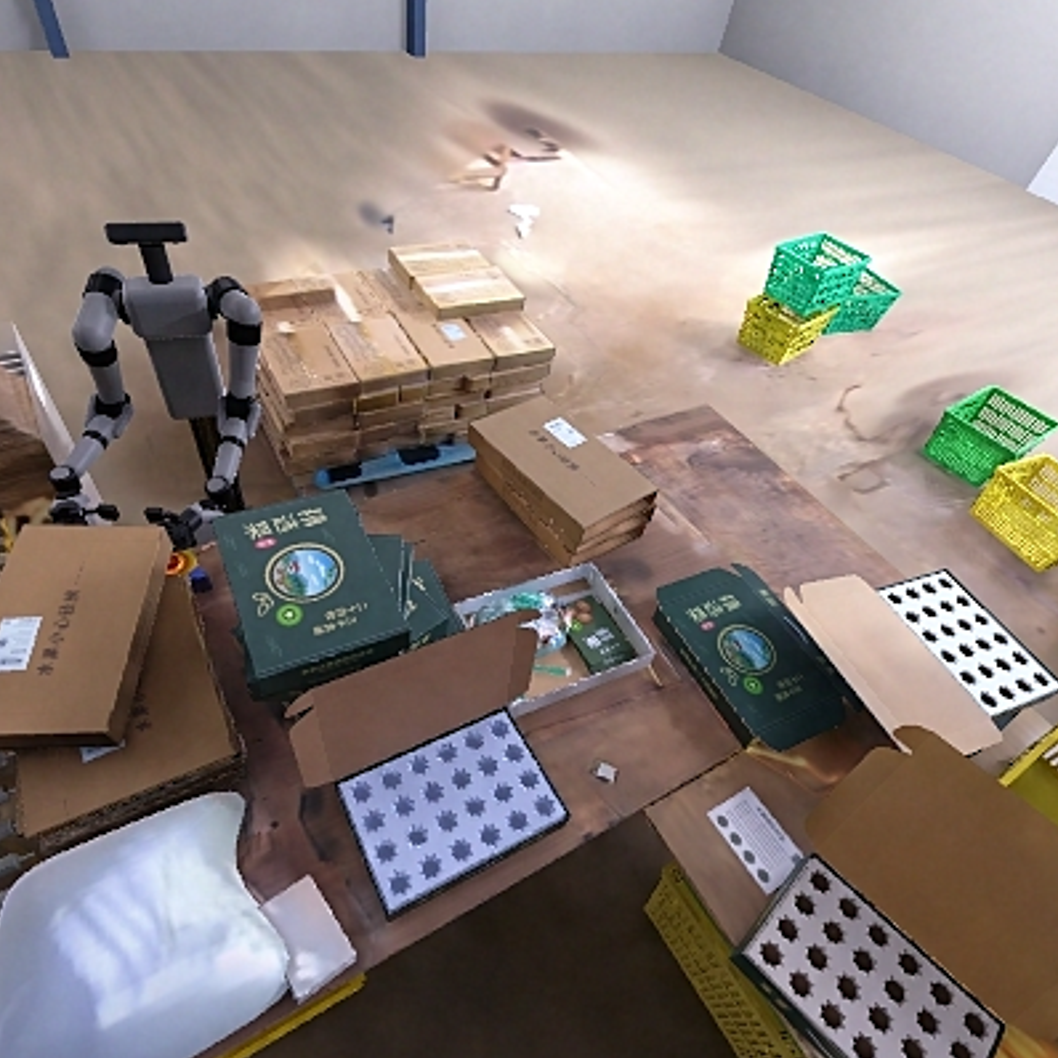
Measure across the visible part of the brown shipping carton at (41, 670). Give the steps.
Real size ≈ 52.7 cm
Opposite edges: (21, 749), (80, 526)
Apparent size = √((80 - 21)² + (749 - 526)²) = 231 px
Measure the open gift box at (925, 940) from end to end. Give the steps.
Real size ≈ 65.3 cm
Opposite edges: (818, 1052), (1046, 816)
Apparent size = √((1046 - 818)² + (1052 - 816)²) = 328 px
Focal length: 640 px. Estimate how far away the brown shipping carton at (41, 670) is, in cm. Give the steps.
Distance = focal length × real size / apparent size = 640 × 52.7 / 231 = 146.0 cm
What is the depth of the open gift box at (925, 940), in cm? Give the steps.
Distance = focal length × real size / apparent size = 640 × 65.3 / 328 = 127.4 cm
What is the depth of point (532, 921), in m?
2.007
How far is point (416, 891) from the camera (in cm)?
129.0
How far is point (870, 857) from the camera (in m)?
1.390
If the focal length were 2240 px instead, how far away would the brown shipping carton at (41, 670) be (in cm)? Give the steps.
Distance = focal length × real size / apparent size = 2240 × 52.7 / 231 = 511.0 cm
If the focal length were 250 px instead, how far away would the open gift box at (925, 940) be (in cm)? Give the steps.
Distance = focal length × real size / apparent size = 250 × 65.3 / 328 = 49.8 cm
